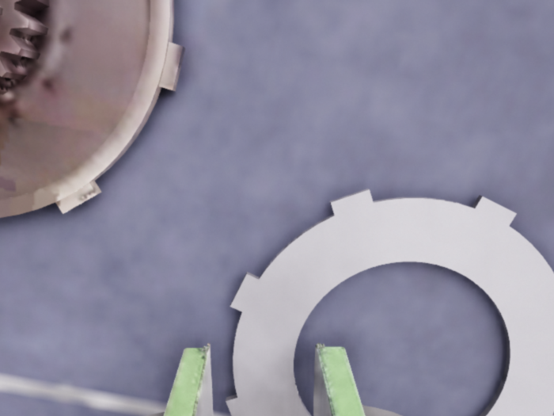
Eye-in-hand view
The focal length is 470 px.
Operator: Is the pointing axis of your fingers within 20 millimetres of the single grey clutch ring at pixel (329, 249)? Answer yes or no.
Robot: No.
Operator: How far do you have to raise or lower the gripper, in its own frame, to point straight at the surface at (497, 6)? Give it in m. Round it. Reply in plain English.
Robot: In the end effector's frame, the vertical correction needed to align with the surface at (497, 6) is 0.10 metres up.
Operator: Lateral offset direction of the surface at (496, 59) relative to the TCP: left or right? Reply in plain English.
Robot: To line up with the surface at (496, 59), the gripper must shift right.
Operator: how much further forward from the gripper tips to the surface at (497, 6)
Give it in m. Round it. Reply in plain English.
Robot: To be level with the surface at (497, 6), the gripper must still advance 0.01 metres.
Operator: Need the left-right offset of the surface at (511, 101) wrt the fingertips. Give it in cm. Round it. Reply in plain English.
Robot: Centering the tool tip on the surface at (511, 101) calls for a sideways translation of 7 centimetres to the right.
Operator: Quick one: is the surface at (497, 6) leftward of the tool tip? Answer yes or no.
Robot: No.
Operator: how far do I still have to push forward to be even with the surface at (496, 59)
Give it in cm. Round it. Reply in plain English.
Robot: For the fingertips to be even with the surface at (496, 59), the arm must advance 1 centimetre.
